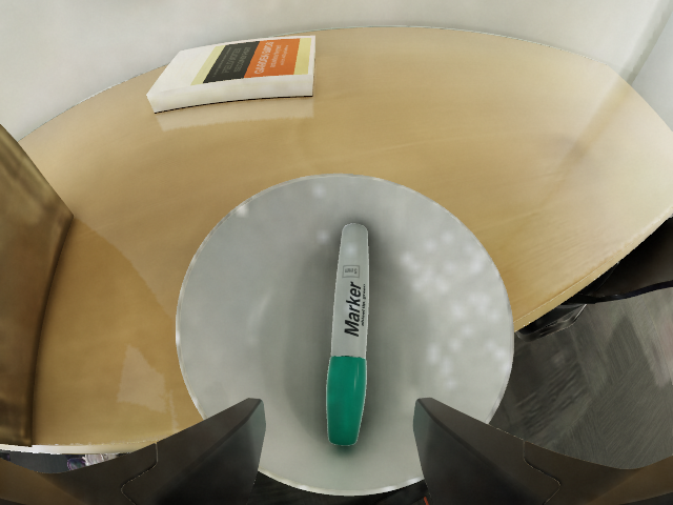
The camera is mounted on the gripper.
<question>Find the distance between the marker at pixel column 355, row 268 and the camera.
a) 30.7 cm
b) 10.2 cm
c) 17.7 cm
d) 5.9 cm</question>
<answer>c</answer>
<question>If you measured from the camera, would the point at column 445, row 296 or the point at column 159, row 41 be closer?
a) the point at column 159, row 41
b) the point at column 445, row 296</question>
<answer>b</answer>
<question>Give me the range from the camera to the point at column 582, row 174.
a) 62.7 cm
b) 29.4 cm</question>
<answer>b</answer>
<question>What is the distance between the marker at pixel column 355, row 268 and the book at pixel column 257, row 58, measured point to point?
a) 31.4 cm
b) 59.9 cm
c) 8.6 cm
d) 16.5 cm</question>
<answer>a</answer>
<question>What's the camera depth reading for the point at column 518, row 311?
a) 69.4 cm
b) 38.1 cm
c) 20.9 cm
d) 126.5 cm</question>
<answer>c</answer>
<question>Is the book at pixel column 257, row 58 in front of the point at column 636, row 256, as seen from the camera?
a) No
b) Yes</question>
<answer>b</answer>
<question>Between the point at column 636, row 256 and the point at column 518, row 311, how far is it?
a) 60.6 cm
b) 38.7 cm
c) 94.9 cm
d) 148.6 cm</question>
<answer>a</answer>
